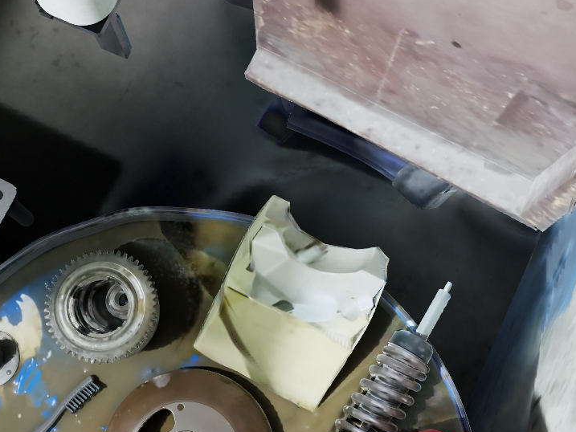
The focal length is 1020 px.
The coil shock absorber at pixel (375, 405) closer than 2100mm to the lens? yes
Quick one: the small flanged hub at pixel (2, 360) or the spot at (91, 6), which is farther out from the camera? small flanged hub at pixel (2, 360)
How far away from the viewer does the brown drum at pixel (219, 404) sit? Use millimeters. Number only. 943
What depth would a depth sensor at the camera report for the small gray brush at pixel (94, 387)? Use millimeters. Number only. 974
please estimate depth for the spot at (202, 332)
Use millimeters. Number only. 985
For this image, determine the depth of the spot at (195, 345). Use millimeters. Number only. 989
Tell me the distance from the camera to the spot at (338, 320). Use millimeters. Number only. 956
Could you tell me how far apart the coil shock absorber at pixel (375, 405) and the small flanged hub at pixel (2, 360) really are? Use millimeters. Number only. 355
